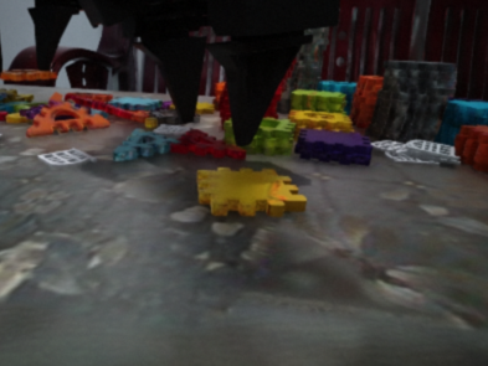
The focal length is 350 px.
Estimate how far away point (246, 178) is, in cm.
20.3
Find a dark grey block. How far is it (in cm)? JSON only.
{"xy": [407, 88], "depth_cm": 29.8}
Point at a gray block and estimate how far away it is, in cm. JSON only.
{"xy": [453, 67], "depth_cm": 27.9}
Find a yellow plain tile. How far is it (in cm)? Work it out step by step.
Position in the image: (251, 186)
Edges: (197, 191), (297, 193)
Span in the image = √((297 − 197)² + (193 − 191)²) = 100 px
True span ≈ 5.4 cm
Distance from the camera = focal length × true span / span in the image = 350 × 5.4 / 100 = 18.9 cm
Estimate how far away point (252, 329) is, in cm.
10.4
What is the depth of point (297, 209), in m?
0.177
